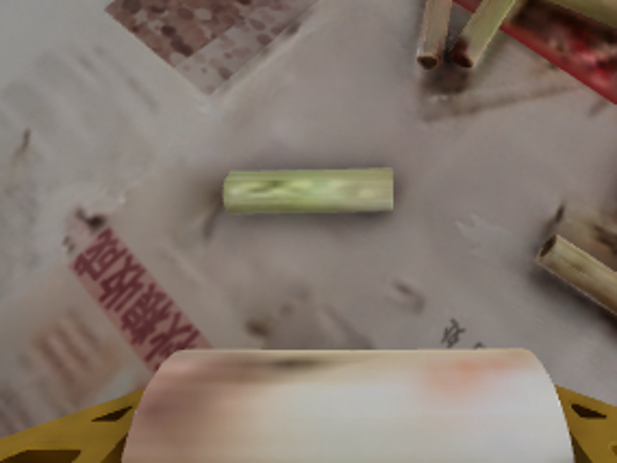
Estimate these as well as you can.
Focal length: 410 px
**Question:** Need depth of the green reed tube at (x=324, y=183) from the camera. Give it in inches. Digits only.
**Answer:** 6

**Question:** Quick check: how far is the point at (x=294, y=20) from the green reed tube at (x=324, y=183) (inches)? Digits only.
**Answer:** 4

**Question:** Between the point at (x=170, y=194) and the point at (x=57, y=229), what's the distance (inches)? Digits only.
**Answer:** 2

